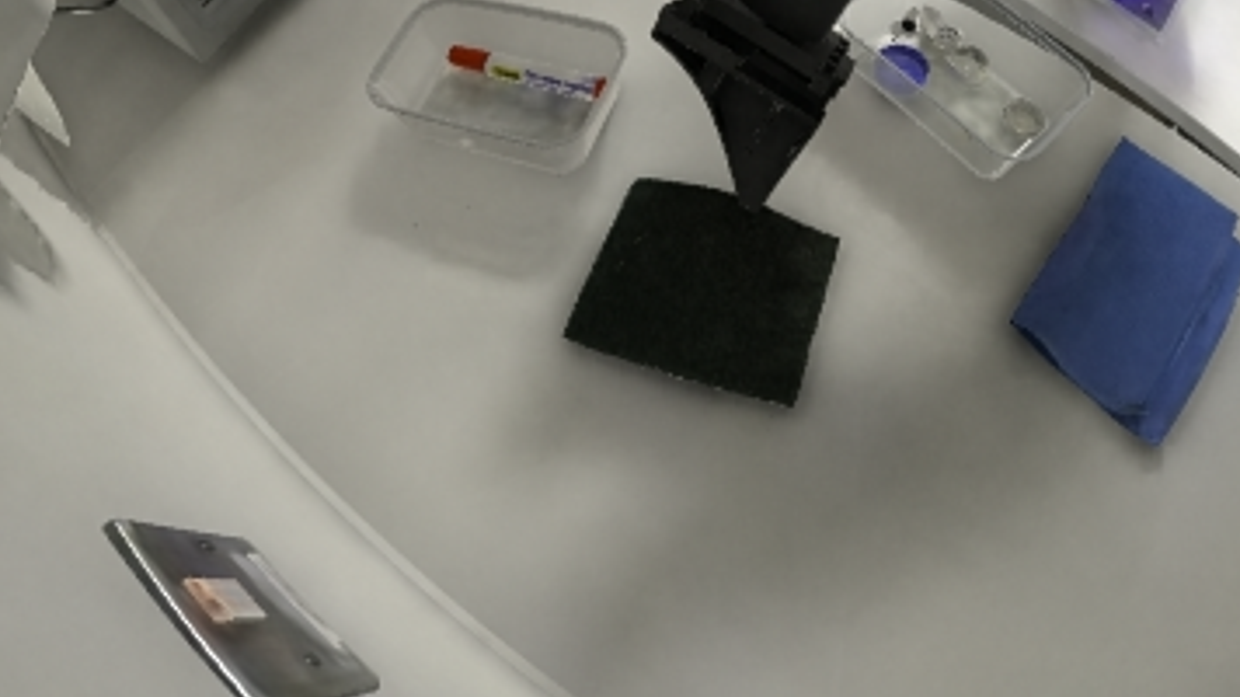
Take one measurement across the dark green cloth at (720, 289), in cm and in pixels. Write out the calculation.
True size ≈ 14.4 cm
Edge pixels: (599, 251), (818, 321)
Size in the image = √((818 - 599)² + (321 - 251)²) = 230 px
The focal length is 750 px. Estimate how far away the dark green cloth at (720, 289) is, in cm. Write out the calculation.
Depth = focal length · true size / size in the image = 750 · 14.4 / 230 = 47.0 cm
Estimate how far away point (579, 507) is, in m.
0.421
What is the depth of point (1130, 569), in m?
0.397
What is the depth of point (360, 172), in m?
0.505
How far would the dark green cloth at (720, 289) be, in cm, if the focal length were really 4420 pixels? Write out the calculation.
Depth = focal length · true size / size in the image = 4420 · 14.4 / 230 = 276.7 cm
